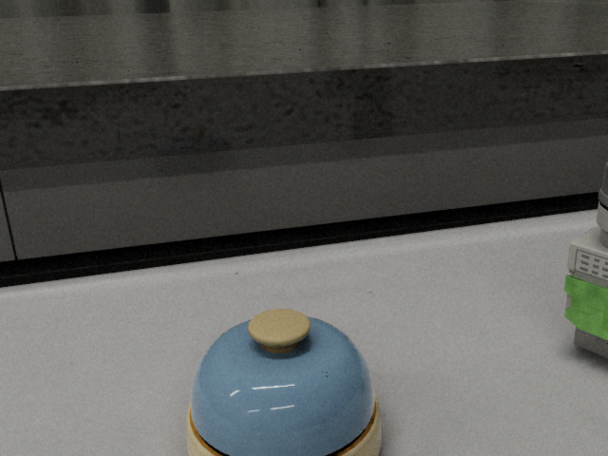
The spot at 203,420 has a depth from the camera of 18.0 centimetres.
In terms of distance to the camera, between the spot at 117,186 and the spot at 144,393 the larger belongs to the spot at 117,186.
Measured from the camera, the spot at 431,65 is 31.8 centimetres away.
Between the spot at 99,4 and the spot at 375,245, the greater distance from the camera belongs to the spot at 99,4.
The depth at the spot at 448,389 is 22.4 centimetres.
